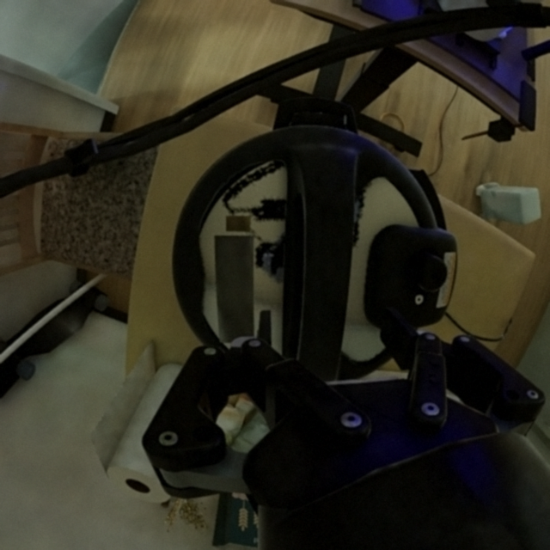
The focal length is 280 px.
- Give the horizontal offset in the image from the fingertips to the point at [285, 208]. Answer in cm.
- For the point at [285, 208]: 2.2 cm left.
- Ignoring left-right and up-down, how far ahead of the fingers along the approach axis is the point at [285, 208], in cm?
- I'd say 6.3 cm.
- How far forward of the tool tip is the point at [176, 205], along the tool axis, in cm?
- Still 33.4 cm.
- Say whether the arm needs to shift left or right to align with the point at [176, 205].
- Hmm, left.
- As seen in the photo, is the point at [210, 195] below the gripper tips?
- No.
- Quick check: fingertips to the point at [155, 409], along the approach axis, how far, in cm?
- 18.3 cm forward.
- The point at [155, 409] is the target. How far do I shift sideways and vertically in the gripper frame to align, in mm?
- Aligning the claw with the point at [155, 409] in the end effector's frame takes 235 mm left and 270 mm down.
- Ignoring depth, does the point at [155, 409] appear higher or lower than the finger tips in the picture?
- The point at [155, 409] is lower in the picture.
